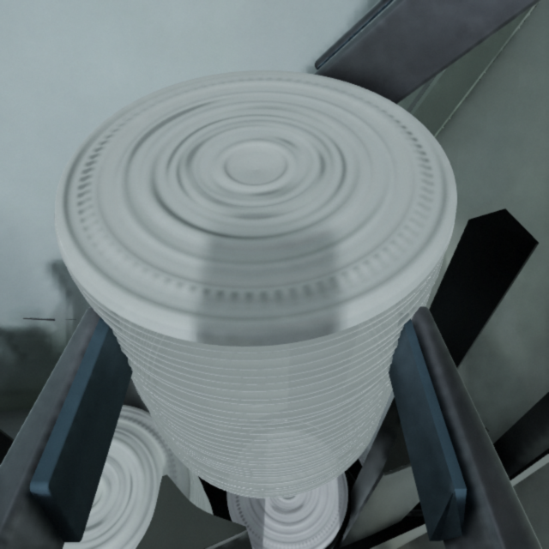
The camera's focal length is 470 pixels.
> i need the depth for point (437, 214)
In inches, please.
Approximately 4.1 in.
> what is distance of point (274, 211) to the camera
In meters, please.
About 0.103 m.
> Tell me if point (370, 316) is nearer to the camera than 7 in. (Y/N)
Y.
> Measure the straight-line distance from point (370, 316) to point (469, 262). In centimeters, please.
It's about 23.7 cm.
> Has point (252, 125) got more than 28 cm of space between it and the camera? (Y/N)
N.
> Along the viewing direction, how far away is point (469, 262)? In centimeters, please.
Approximately 30.1 cm.
